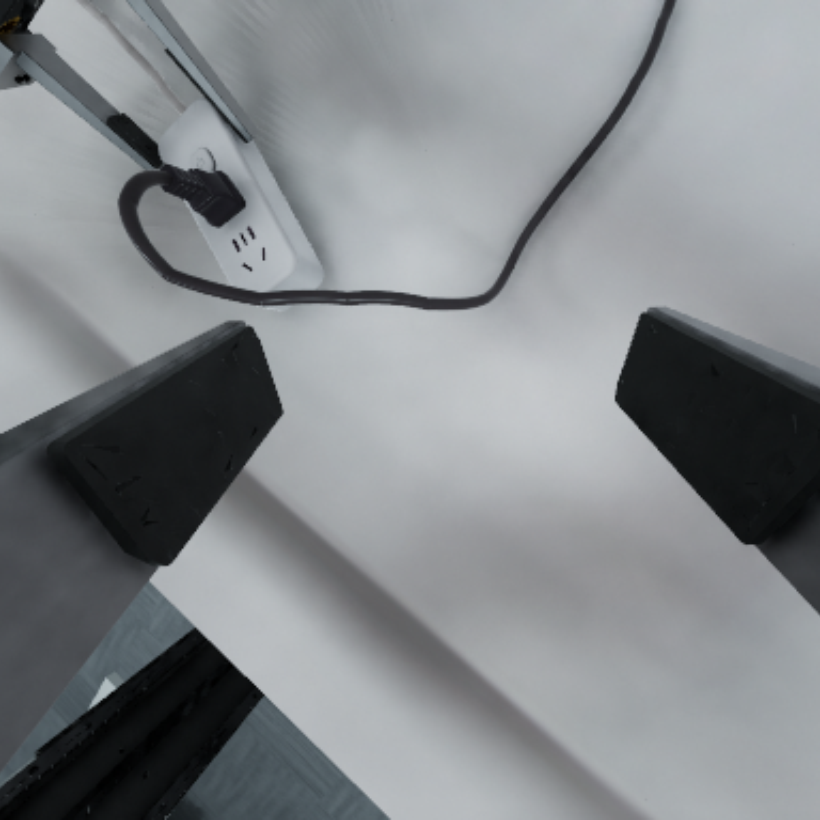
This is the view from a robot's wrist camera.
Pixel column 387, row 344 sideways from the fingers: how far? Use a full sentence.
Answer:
Compared with the fingertips, pixel column 387, row 344 sits off to the side by 3.9 cm to the left.
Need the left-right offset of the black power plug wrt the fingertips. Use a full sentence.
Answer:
To line the gripper up with the black power plug, it needs to move 12.0 cm to the left.
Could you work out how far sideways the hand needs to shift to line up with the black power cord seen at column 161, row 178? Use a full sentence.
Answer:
Lining my fingers up with the black power cord seen at column 161, row 178 takes a sideways move of 12.8 cm to the left.
